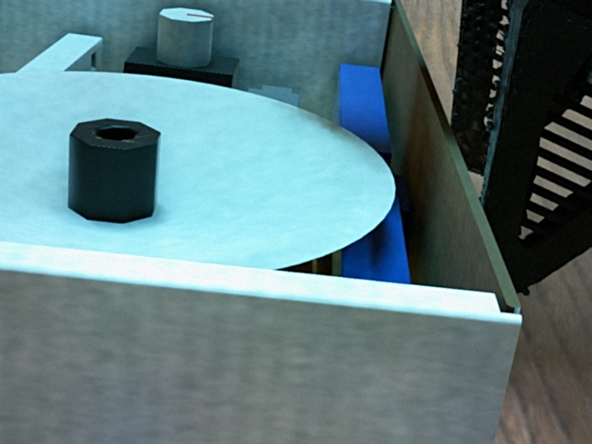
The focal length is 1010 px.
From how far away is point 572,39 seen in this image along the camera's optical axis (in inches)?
8.82

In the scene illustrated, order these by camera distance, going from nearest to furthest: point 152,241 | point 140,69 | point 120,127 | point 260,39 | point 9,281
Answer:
1. point 9,281
2. point 152,241
3. point 120,127
4. point 140,69
5. point 260,39

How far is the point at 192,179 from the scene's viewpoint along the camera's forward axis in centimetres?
27.0

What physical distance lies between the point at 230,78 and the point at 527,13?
0.584 feet

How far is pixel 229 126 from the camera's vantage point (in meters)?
0.290

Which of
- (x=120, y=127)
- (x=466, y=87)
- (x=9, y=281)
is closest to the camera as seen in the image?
(x=9, y=281)

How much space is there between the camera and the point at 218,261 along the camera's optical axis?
200 mm

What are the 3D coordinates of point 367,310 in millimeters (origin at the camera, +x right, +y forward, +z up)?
(12, 167, -15)

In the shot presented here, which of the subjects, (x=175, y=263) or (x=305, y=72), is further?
(x=305, y=72)

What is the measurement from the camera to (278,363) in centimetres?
17.2

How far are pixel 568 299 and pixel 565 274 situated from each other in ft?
0.061

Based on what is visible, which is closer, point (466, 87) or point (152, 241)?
point (152, 241)

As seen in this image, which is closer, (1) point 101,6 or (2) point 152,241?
(2) point 152,241

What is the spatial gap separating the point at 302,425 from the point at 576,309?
0.504ft

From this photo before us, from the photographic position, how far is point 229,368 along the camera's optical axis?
0.565ft

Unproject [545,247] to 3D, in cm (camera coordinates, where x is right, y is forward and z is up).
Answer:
(6.5, 26.3, -0.7)

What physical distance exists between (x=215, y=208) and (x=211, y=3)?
0.179m

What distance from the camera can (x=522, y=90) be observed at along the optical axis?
0.235m

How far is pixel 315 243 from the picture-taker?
0.213 m

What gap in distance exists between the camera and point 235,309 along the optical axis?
0.550 feet

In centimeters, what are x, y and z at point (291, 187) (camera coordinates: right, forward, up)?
(-0.1, 25.6, 0.9)

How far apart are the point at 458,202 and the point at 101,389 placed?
0.093 meters
